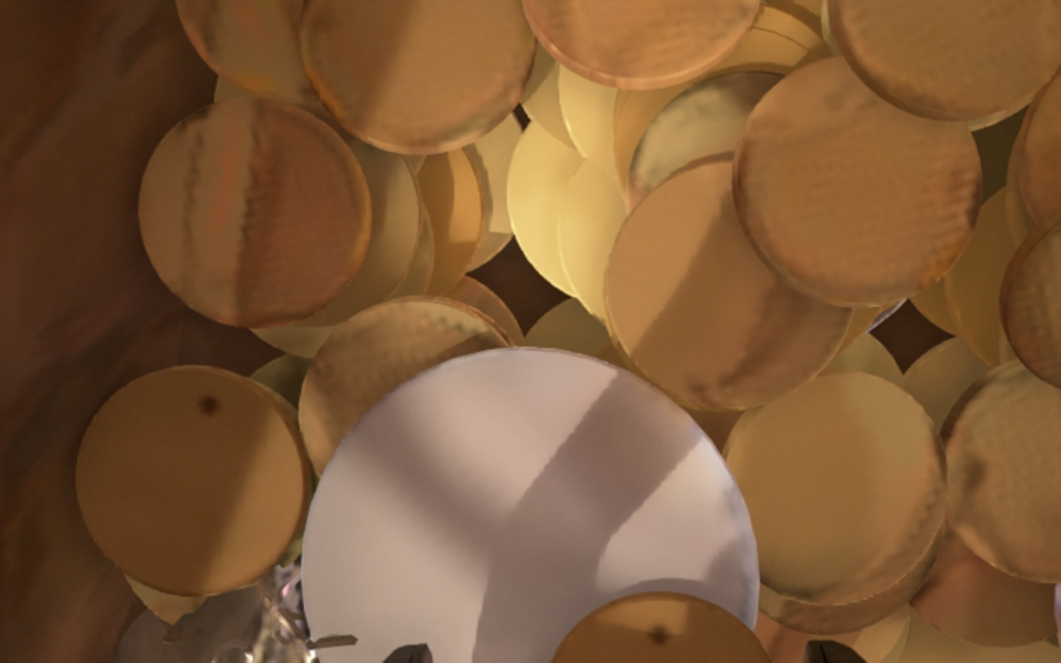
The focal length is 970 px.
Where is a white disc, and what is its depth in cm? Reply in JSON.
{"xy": [557, 520], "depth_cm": 10.8}
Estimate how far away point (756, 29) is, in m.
0.107
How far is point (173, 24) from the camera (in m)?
0.114
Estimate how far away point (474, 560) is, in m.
0.109
